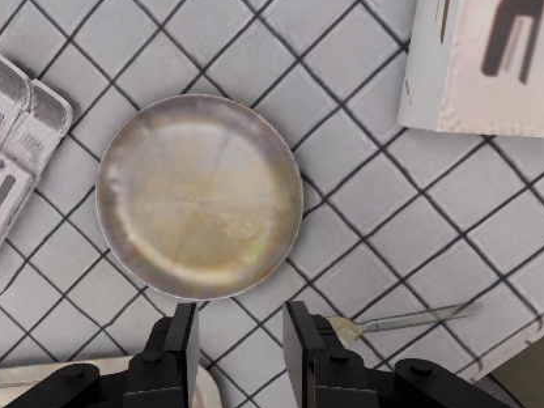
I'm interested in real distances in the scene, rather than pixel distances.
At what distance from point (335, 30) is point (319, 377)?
22.5 centimetres

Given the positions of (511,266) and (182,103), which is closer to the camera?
(182,103)

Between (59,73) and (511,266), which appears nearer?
(59,73)

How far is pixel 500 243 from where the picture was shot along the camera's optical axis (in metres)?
0.302

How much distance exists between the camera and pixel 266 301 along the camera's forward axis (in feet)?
1.038

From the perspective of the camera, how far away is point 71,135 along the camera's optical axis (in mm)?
292

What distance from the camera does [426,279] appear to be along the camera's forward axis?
1.016 ft

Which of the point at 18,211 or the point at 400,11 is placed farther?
the point at 18,211

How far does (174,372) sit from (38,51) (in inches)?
10.28

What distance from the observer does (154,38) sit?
0.916ft

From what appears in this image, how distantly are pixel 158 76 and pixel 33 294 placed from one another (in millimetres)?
191

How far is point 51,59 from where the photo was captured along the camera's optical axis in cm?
28.1

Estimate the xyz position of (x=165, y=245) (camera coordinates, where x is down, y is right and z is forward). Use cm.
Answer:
(2.9, -7.6, 30.5)

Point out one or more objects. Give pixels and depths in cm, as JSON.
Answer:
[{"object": "translucent spoon", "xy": [412, 319], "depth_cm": 31.0}, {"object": "round metal plate", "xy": [221, 219], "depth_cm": 30.1}]

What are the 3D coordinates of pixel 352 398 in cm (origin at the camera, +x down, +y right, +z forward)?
(3.9, 1.6, 9.0)

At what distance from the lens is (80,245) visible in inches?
12.15

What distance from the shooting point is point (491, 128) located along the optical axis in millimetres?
232

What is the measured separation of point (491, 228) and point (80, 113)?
279 mm
